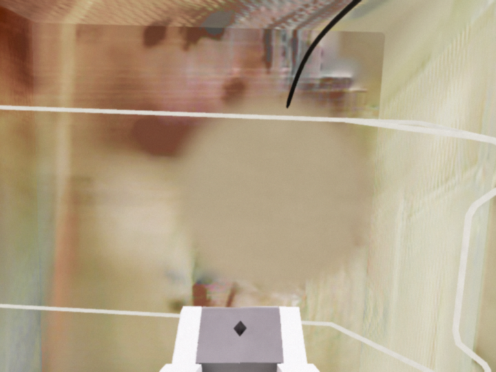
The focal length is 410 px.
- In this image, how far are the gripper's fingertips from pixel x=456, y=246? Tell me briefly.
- It measures 13.8 inches.
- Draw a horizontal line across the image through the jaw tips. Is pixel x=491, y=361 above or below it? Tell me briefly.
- Pixel x=491, y=361 appears below the jaw tips in the image.
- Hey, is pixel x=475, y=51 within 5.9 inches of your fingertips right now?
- No
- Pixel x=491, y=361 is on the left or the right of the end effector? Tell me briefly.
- From what I can see, right.
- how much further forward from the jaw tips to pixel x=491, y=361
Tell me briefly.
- 4.8 inches more.
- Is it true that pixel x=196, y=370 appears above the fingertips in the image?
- No.
